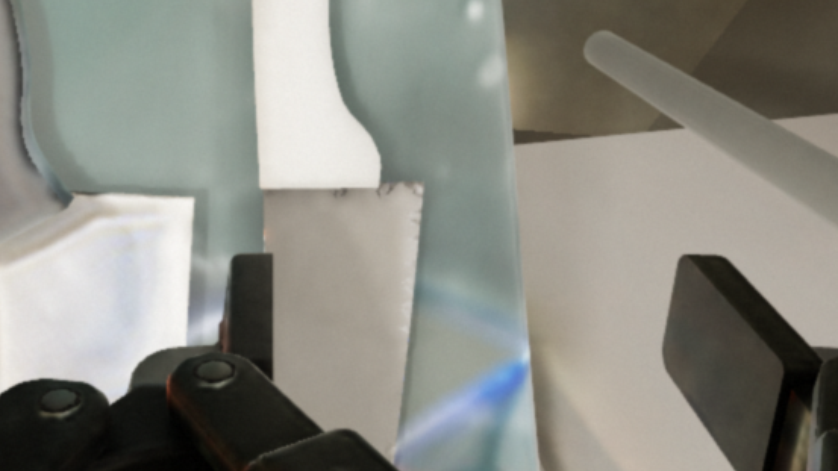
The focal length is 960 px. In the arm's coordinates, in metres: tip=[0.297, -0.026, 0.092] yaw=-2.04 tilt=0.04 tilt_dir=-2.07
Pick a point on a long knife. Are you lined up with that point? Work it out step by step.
Long knife: at (303, 115)
Spot straight below the gripper: (364, 83)
Offset right in the picture ≈ -0.020 m
Offset up in the picture ≈ -0.005 m
Picture right, in the arm's axes = (cos(yaw), sin(yaw)) = (cos(-2.04), sin(-2.04)) = (-0.452, -0.892)
Picture up, in the arm's axes = (-sin(yaw), cos(yaw)) = (0.892, -0.452)
Move = offset right × picture right + offset up × picture up = -0.020 × (-0.452, -0.892) + (-0.005) × (0.892, -0.452) = (0.005, 0.020) m
Goal = tip + move = (0.297, -0.026) + (0.005, 0.020) = (0.302, -0.006) m
Length of the move = √(0.005² + 0.020²) = 0.021 m
Lined up (within 0.02 m)? 0.021 ≥ 0.02, so no
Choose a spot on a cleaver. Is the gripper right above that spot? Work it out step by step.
Cleaver: at (52, 243)
Spot straight below the gripper: (364, 83)
Offset right in the picture ≈ -0.101 m
Offset up in the picture ≈ -0.049 m
Picture right, in the arm's axes = (cos(yaw), sin(yaw)) = (cos(-2.04), sin(-2.04)) = (-0.452, -0.892)
Picture up, in the arm's axes = (-sin(yaw), cos(yaw)) = (0.892, -0.452)
Move = offset right × picture right + offset up × picture up = -0.101 × (-0.452, -0.892) + (-0.049) × (0.892, -0.452) = (0.002, 0.112) m
Goal = tip + move = (0.297, -0.026) + (0.002, 0.112) = (0.299, 0.086) m
Length of the move = √(0.002² + 0.112²) = 0.112 m
Lined up (within 0.02 m)? 0.112 ≥ 0.02, so no
